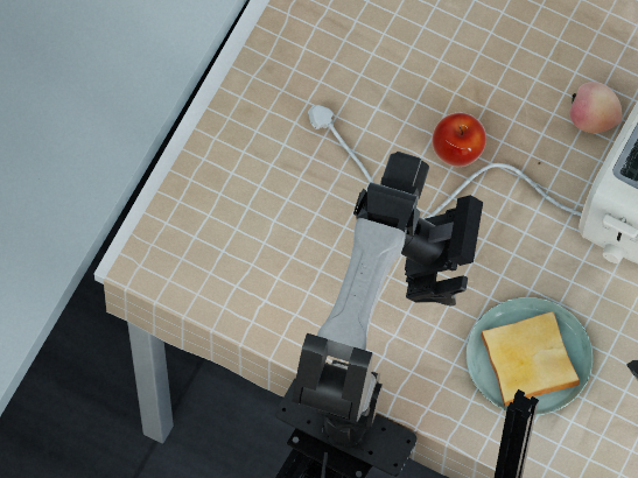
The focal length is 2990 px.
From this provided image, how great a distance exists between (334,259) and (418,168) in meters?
0.408

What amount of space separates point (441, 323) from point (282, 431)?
0.792 metres

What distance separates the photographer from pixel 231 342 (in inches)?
170.97

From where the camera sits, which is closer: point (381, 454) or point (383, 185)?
point (383, 185)

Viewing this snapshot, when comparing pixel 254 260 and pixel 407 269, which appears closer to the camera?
pixel 407 269

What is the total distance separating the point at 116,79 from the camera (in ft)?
14.688

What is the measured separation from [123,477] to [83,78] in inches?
33.86

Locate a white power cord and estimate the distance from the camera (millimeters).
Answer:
(316,113), 4445 millimeters

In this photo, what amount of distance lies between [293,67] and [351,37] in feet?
0.332

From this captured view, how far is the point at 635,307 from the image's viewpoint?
4.367 meters

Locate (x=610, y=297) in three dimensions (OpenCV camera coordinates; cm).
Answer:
(42.7, 8.6, 437.3)

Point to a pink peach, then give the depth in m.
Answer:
[593, 105], 4.421 m

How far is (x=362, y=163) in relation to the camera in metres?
4.456

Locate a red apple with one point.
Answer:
(450, 147)

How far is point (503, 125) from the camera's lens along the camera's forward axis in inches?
176.44

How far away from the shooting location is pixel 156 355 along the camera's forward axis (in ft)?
15.465

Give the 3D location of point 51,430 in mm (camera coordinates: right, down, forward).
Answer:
(-454, 326, 5080)

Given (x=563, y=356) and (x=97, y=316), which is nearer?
(x=563, y=356)

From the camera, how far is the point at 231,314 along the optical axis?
435.9 centimetres

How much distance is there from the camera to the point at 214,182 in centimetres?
444.2
